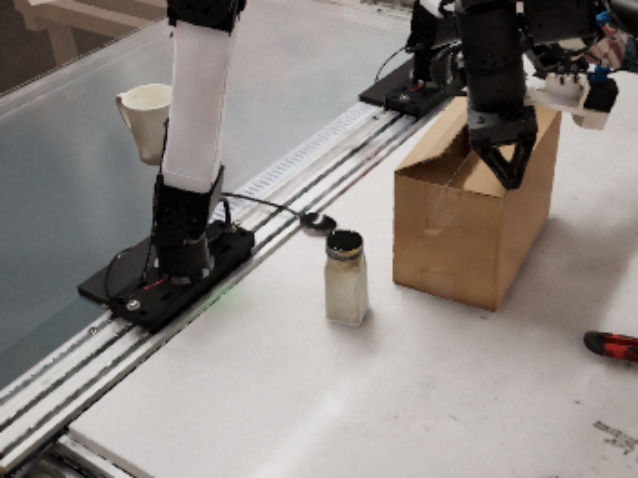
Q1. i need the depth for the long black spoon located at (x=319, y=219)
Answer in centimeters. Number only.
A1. 115.1

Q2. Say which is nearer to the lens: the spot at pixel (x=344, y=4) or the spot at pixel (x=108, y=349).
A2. spot at pixel (x=108, y=349)

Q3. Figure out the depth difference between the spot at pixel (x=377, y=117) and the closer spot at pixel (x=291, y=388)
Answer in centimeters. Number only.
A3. 47.6

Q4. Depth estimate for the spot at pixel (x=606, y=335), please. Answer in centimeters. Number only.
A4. 92.0

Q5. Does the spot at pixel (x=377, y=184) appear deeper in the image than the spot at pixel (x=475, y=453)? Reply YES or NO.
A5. YES.

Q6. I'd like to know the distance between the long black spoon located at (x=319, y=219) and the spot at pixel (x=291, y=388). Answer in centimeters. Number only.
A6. 31.1

